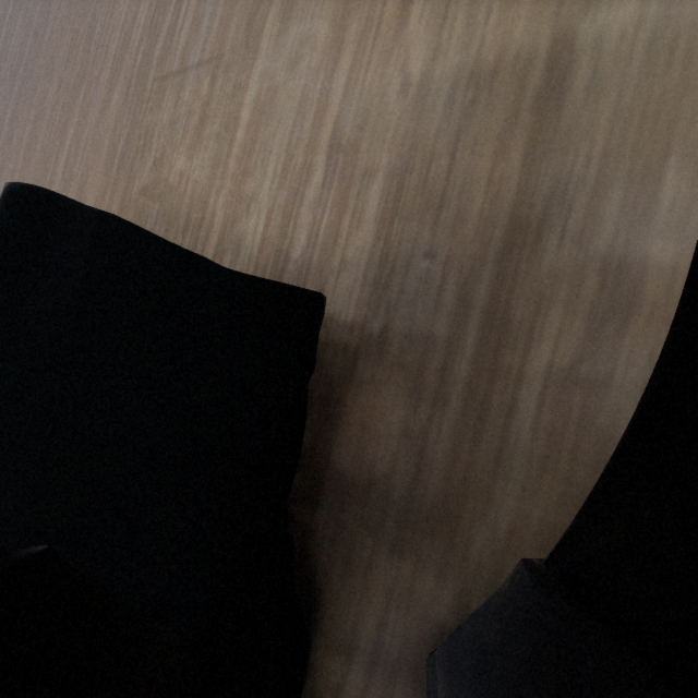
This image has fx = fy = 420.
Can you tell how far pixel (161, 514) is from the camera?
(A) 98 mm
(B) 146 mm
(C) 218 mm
A
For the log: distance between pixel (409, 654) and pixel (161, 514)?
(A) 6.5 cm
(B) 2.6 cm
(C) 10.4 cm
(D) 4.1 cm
A
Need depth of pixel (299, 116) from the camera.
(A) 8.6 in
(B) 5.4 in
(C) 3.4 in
B
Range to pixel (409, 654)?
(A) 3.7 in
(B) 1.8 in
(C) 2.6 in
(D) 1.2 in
A
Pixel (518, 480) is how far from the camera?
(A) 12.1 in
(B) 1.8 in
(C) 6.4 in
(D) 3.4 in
D
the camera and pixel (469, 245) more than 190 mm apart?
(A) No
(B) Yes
A
